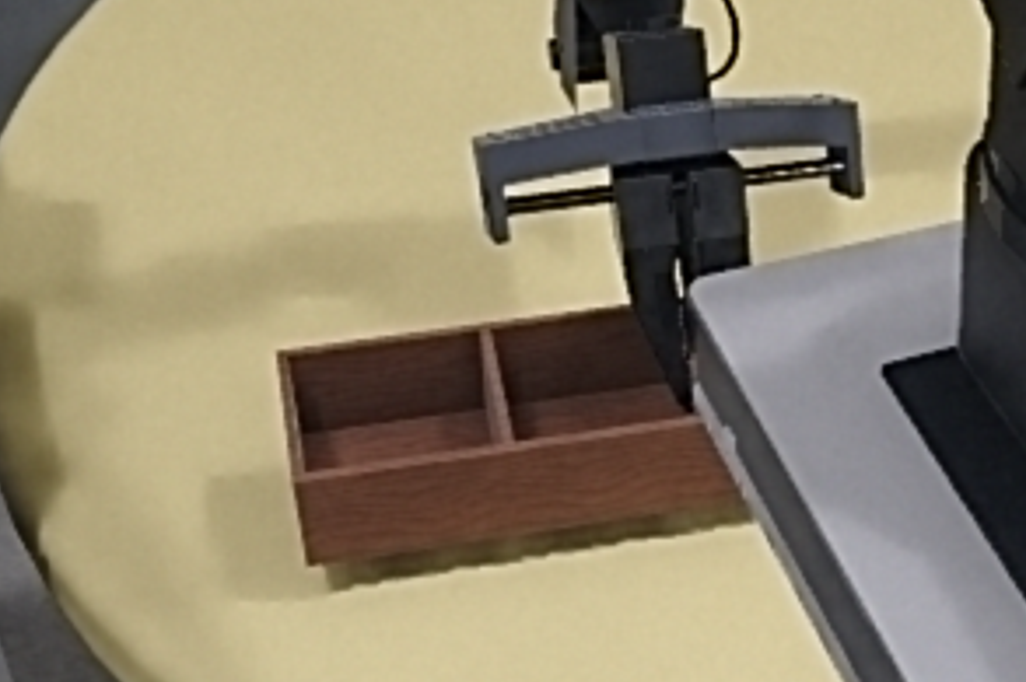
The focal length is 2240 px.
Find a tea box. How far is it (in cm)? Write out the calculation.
Position in the image: (362, 442)
Edge pixels: (492, 322), (524, 534)
Size in the image = √((524 − 492)² + (534 − 322)²) = 214 px
Actual size ≈ 8.5 cm
Depth = focal length × actual size / size in the image = 2240 × 8.5 / 214 = 89.0 cm
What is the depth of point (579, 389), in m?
0.926
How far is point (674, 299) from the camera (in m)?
0.869
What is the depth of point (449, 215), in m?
1.080
